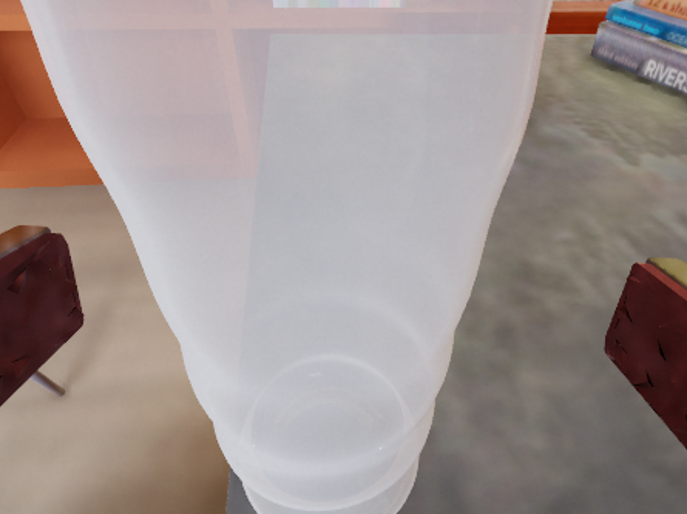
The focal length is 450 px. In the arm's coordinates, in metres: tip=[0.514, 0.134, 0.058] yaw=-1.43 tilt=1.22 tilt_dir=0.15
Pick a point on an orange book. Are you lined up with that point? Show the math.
Orange book: at (673, 0)
Going straight down, the gripper lands at: (340, 491)
Gap right in the image ≈ 0.246 m
Gap up in the image ≈ 0.364 m
Image right, in the arm's axes = (cos(yaw), sin(yaw)) = (cos(-1.43), sin(-1.43)) = (0.140, -0.990)
Image up, in the arm's axes = (-sin(yaw), cos(yaw)) = (0.990, 0.140)
Move = gap right × image right + gap up × image up = 0.246 × (0.140, -0.990) + 0.364 × (0.990, 0.140) = (0.395, -0.193) m
Goal = tip + move = (0.514, 0.134) + (0.395, -0.193) = (0.909, -0.059) m
Length of the move = √(0.395² + (-0.193)²) = 0.440 m
Lined up (within 0.02 m)? 0.440 ≥ 0.02, so no
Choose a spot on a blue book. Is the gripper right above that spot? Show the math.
Blue book: at (646, 19)
Going straight down, the gripper lands at: (340, 491)
Gap right in the image ≈ 0.229 m
Gap up in the image ≈ 0.362 m
Image right, in the arm's axes = (cos(yaw), sin(yaw)) = (cos(-1.43), sin(-1.43)) = (0.140, -0.990)
Image up, in the arm's axes = (-sin(yaw), cos(yaw)) = (0.990, 0.140)
Move = gap right × image right + gap up × image up = 0.229 × (0.140, -0.990) + 0.362 × (0.990, 0.140) = (0.390, -0.176) m
Goal = tip + move = (0.514, 0.134) + (0.390, -0.176) = (0.904, -0.042) m
Length of the move = √(0.390² + (-0.176)²) = 0.428 m
Lined up (within 0.02 m)? 0.428 ≥ 0.02, so no
